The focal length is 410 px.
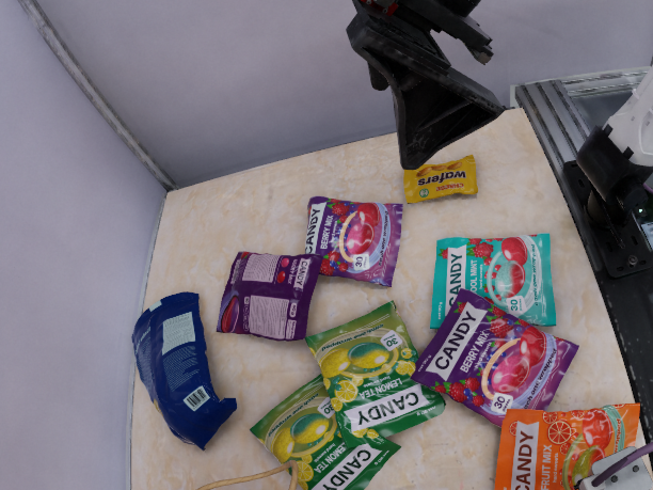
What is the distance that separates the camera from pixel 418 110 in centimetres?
22.9

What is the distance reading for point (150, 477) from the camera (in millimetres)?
523

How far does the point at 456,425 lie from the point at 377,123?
0.551 m

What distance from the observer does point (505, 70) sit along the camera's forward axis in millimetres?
636

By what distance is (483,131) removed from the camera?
0.629 m

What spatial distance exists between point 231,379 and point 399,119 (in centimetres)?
46.4

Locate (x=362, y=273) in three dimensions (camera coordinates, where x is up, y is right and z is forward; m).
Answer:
(-0.039, 0.048, 0.553)

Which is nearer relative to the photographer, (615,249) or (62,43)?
(615,249)

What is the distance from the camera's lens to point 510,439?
38.4 cm

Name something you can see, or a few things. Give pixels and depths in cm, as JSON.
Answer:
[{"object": "purple snack bag", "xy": [502, 345], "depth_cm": 42.7}, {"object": "yellow snack bag", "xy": [429, 184], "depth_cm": 59.8}, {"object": "blue bag", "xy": [172, 337], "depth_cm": 56.7}, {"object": "green snack bag", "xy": [366, 397], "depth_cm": 46.4}]

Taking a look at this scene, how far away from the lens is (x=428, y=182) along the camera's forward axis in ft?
1.967

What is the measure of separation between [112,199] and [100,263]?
5.01 inches

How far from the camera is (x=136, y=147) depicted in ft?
2.531

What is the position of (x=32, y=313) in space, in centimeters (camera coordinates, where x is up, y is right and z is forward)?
(-10.2, -43.3, 49.7)

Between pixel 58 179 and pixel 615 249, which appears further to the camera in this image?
pixel 58 179

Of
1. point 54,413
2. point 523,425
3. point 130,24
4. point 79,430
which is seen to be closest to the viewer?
point 523,425

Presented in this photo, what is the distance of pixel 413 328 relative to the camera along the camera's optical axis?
510 millimetres

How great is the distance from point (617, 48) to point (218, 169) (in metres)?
0.839
